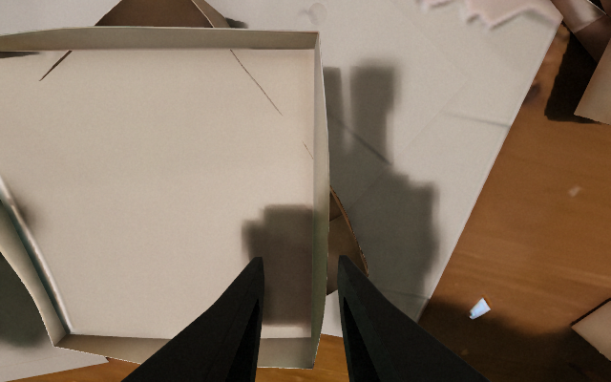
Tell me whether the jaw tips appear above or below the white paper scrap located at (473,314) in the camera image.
The jaw tips appear above the white paper scrap located at (473,314) in the camera image.
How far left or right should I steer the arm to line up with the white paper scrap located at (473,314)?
It's 0.153 m to the right.
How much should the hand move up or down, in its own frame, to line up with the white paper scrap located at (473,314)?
That's 0.137 m down, gripper frame.
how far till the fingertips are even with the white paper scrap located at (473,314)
Something like 0.077 m.
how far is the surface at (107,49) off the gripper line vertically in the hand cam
Target offset 0.074 m up.
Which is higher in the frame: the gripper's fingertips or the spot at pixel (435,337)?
The gripper's fingertips are higher in the frame.
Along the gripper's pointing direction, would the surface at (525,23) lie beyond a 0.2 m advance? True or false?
false
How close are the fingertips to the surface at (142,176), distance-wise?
Something like 0.079 m.
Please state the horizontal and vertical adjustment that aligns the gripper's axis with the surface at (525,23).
0.128 m to the right and 0.085 m up, roughly.
